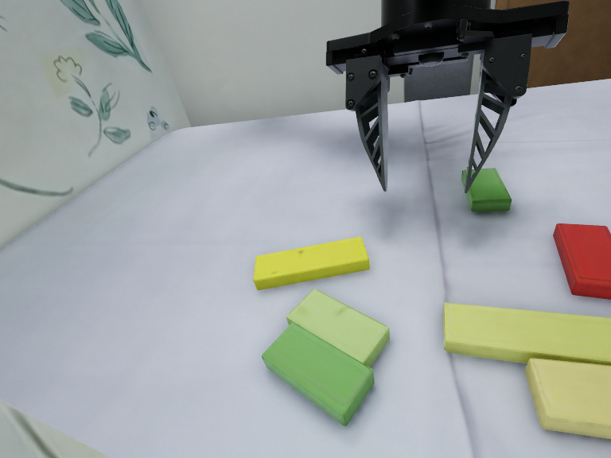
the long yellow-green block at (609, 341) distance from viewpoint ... 0.16 meters
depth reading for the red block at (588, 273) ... 0.19 meters
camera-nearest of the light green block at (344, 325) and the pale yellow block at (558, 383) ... the pale yellow block
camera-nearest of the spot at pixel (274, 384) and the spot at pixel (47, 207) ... the spot at pixel (274, 384)
